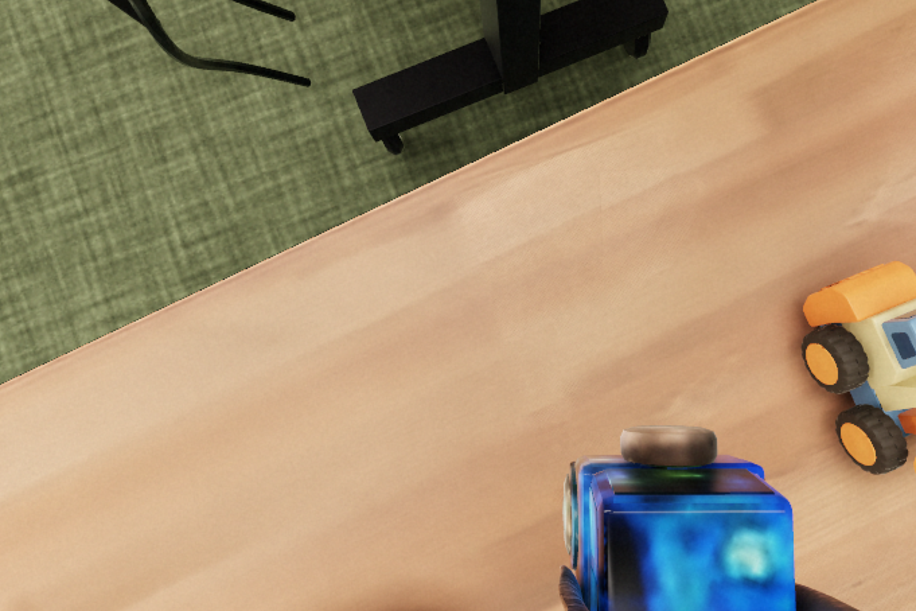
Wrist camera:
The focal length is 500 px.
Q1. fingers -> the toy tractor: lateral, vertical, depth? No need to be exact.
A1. Right 13 cm, up 6 cm, forward 9 cm

